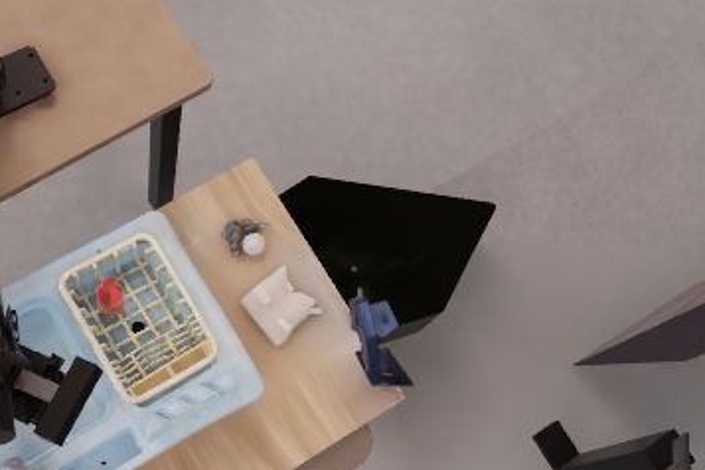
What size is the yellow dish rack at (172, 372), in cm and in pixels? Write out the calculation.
True span ≈ 18.5 cm
Edges: (101, 252), (176, 382)
Span in pixels = √((176 − 101)² + (382 − 252)²) = 150 px
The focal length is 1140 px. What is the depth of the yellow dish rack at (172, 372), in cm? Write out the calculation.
Distance from the camera = focal length × true span / span in pixels = 1140 × 18.5 / 150 = 140.6 cm
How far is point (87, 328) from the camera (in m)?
1.372
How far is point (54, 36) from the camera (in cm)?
157.6
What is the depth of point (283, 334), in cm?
150.2
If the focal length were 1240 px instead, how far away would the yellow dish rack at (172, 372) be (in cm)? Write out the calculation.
Distance from the camera = focal length × true span / span in pixels = 1240 × 18.5 / 150 = 152.9 cm
